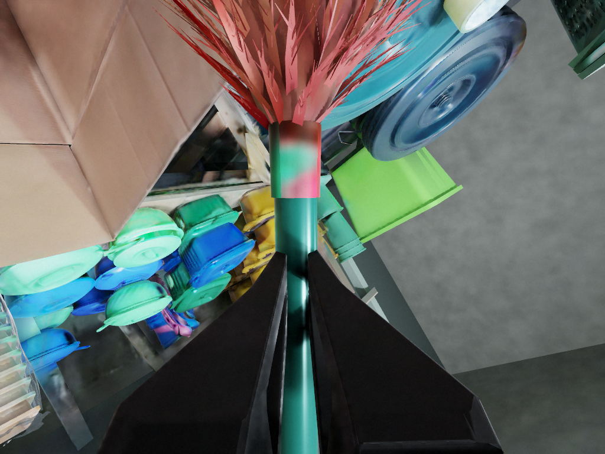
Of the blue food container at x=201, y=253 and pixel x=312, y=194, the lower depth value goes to pixel x=312, y=194.
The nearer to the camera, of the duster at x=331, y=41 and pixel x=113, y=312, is the duster at x=331, y=41.
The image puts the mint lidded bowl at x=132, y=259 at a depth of 83.7 cm.
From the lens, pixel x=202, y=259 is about 91.7 cm away.
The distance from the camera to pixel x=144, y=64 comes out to 44.9 cm.
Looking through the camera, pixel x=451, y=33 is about 59.8 cm away.
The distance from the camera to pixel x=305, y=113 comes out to 9.7 cm.
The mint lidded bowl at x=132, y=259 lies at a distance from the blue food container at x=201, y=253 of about 17.6 cm.
